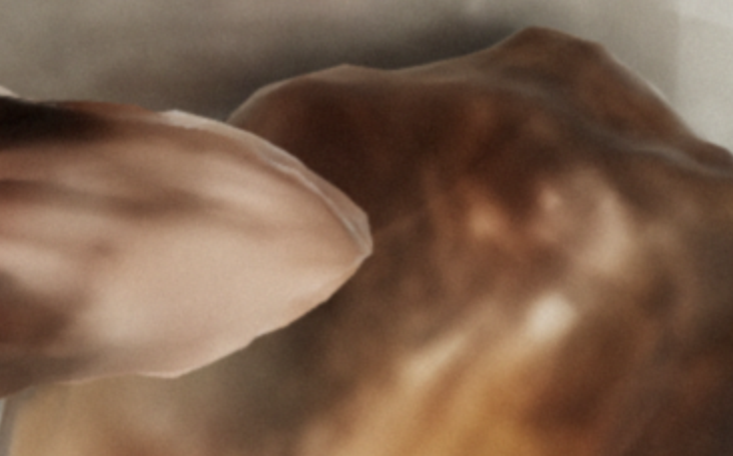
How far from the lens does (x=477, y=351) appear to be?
0.256 meters

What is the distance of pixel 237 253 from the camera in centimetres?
19.7

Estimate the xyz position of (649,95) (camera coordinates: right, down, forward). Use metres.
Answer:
(0.047, -0.022, 0.287)

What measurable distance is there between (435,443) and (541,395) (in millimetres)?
18

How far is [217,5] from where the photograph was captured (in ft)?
0.935

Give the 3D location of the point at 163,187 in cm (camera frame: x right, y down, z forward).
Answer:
(-2.3, -0.5, 19.6)

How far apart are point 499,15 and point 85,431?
0.347 ft

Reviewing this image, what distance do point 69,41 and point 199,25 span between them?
0.021m

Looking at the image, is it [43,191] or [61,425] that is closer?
[43,191]

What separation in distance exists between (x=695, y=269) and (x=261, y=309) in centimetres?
8.8

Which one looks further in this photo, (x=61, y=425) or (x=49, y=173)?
(x=61, y=425)

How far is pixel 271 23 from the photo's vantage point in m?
0.289

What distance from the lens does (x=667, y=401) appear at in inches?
10.55

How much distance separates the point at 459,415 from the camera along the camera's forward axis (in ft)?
0.842

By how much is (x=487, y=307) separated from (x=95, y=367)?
0.250ft

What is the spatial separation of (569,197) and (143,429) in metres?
0.072

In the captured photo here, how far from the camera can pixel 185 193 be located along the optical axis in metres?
0.197

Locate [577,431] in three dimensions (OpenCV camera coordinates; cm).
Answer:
(3.2, 3.1, 26.1)

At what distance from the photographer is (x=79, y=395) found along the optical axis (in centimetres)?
26.0

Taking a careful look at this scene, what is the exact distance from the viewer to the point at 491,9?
0.998 feet
